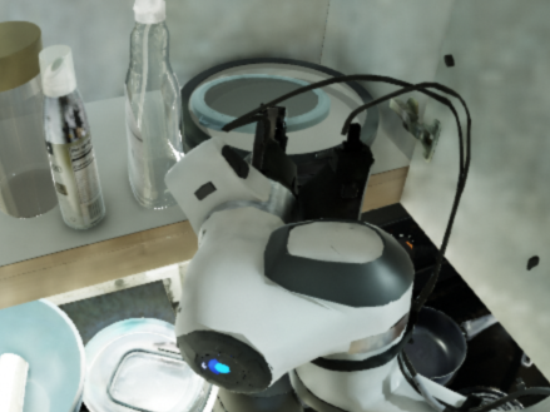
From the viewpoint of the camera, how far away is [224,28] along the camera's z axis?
80.9 cm

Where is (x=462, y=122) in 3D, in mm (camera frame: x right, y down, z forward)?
(220, -99, 595)

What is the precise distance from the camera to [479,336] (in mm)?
1223

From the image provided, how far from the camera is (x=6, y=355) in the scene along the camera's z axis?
0.818m

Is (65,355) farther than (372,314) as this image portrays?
Yes

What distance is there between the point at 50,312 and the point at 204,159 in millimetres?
532

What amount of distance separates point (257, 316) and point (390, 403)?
0.484 ft

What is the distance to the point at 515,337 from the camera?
0.582m

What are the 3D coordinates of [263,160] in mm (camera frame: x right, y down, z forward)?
(-11, -42, 505)

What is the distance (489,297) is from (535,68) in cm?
29.3

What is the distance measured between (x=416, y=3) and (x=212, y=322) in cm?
49.8

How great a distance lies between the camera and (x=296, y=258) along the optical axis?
0.367 m

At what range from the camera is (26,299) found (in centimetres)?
59.5

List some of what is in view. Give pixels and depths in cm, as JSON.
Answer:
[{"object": "clear spray bottle", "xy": [148, 122], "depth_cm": 55.2}, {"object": "clear lid", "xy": [139, 392], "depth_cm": 83.3}]

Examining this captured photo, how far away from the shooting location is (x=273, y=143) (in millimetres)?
525

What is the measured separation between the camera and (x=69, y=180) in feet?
1.804

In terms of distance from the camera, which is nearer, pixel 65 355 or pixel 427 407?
pixel 427 407

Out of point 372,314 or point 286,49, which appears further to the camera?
point 286,49
